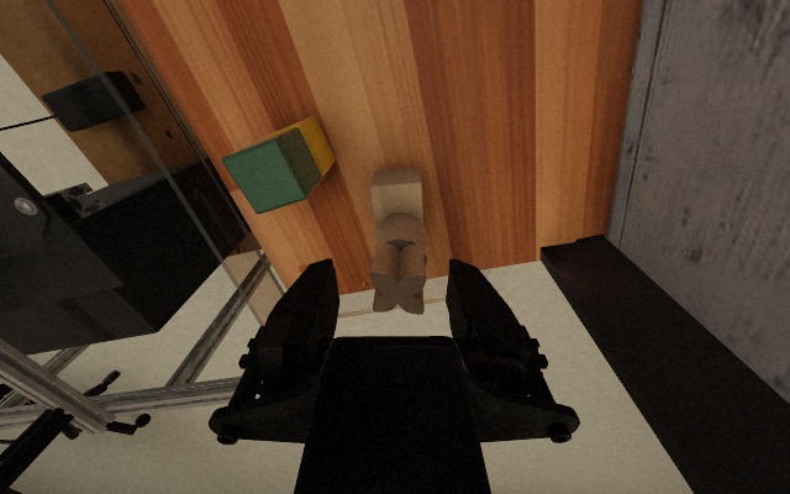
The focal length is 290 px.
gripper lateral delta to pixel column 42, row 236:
Left: 21.2 cm
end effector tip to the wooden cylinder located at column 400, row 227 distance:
3.1 cm
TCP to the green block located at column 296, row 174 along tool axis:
2.0 cm
